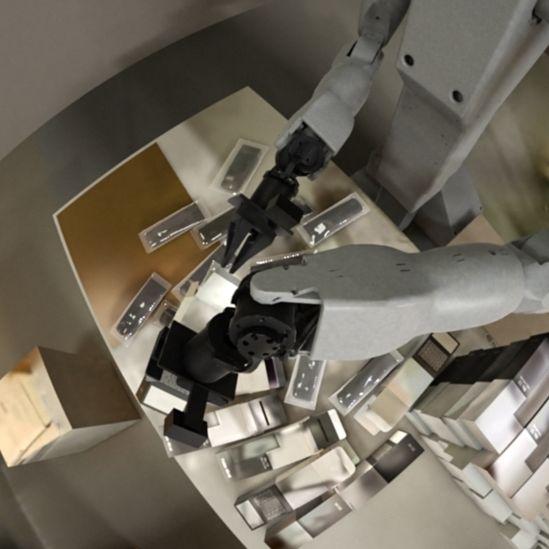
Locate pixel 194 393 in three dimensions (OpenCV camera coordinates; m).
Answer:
(-0.086, 0.127, 0.347)

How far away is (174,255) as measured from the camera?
2.436 ft

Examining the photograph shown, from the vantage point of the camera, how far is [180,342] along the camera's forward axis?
38.9 centimetres

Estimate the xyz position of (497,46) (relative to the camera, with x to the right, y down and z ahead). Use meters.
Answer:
(0.330, -0.344, 0.359)

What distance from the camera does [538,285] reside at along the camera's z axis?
0.35 meters

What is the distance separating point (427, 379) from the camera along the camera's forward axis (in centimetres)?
58.5

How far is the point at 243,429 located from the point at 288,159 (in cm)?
46.9

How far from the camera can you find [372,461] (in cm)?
54.8

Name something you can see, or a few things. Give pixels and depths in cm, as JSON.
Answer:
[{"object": "plastic pouch", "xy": [303, 397], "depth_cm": 61.2}, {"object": "box", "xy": [498, 427], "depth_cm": 33.1}]

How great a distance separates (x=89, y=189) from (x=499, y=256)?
92.6 cm

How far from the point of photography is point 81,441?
106.1 centimetres

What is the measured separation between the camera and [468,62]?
0.42 m

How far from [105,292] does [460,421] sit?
0.73m

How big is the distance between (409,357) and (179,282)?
1.629 feet

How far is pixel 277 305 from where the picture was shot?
0.30 metres

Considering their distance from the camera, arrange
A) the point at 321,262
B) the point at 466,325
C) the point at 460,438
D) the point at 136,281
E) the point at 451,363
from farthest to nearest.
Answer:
1. the point at 136,281
2. the point at 451,363
3. the point at 460,438
4. the point at 466,325
5. the point at 321,262

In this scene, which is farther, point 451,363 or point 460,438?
point 451,363

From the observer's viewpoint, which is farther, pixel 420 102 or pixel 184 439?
pixel 420 102
